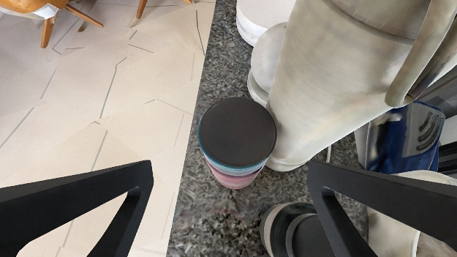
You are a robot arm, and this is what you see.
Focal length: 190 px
How far apart are the jaw tips and the spot at pixel (213,107)? In m, please. Leave out the unit.
Answer:
0.076
if the hand moves 0.1 m straight ahead, does it still fall short of the spot at pixel (247,15)
True or false?
Answer:
True
Robot, how far forward along the gripper's axis is the spot at pixel (187,176) from your fingertips? In m, please. Leave out the unit.
Answer:
0.154
what sideways move puts the gripper in line with the spot at pixel (247,15)? In m, please.
Answer:
0.036 right
